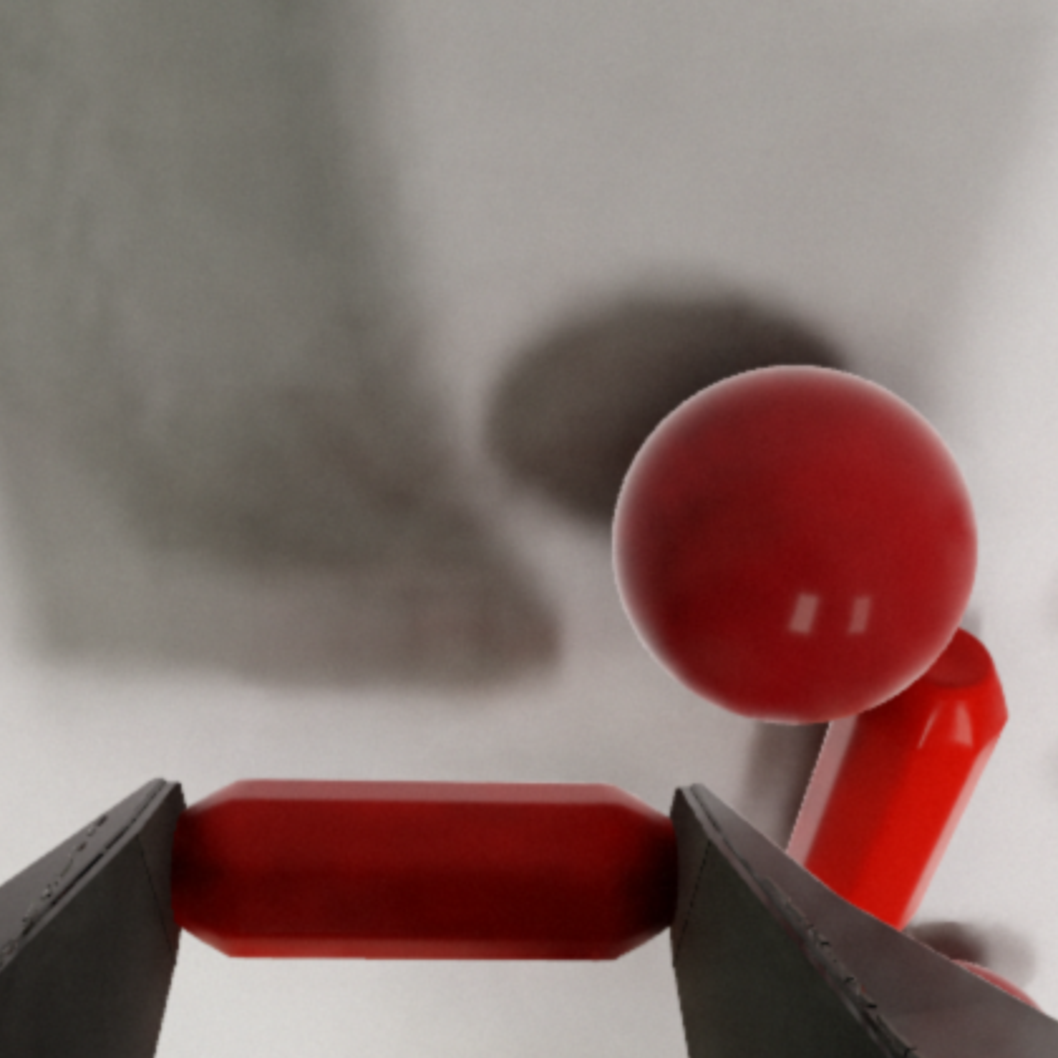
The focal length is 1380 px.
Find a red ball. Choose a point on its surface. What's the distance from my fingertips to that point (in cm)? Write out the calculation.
Where the fingertips would meet: at (426, 769), depth: about 14.2 cm
Red ball: at (731, 552), depth: about 11.6 cm
Ahead = object depth - fingertip depth = 11.6 - 14.2 = -2.6 cm
Right of the fingertips: about 2.7 cm
Down from the fingertips: about -2.3 cm
Total distance = sqrt(ahead^2 + right^2 + down^2) = sqrt((-2.6)^2 + 2.7^2 + (-2.3)^2) = 4.4 cm
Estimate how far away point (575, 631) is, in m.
0.164
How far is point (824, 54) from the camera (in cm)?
11.7
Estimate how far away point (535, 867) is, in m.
0.137
